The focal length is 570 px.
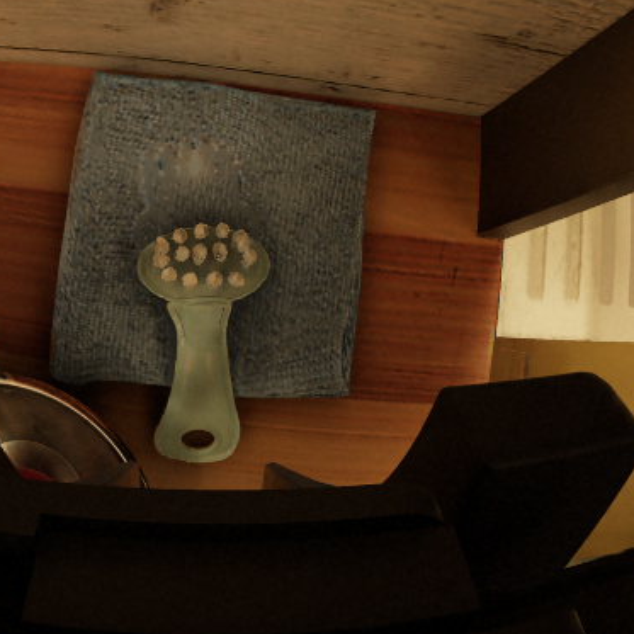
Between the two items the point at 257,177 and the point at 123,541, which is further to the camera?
the point at 257,177

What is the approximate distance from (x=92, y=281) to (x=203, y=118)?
0.215ft

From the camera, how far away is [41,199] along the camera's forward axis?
0.179 metres

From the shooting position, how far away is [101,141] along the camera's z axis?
17.1 cm

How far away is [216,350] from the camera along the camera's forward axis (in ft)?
0.574

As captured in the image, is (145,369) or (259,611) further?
(145,369)

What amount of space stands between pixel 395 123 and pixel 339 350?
85mm

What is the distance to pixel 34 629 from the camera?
3.0 centimetres

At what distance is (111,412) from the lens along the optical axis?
0.615 ft

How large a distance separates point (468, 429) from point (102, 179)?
15.7cm

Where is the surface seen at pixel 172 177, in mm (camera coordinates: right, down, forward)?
(-47, -45, 179)

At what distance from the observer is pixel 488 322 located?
21.2 centimetres

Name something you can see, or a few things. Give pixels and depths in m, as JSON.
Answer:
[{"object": "brush", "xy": [179, 271], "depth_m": 0.170}]

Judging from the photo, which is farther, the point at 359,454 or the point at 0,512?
the point at 359,454

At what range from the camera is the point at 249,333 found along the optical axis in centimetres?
18.7

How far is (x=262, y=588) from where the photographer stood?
0.114 ft

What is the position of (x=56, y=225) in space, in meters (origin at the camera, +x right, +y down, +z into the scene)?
(-0.089, -0.030, 0.181)

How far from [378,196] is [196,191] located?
6.5 cm
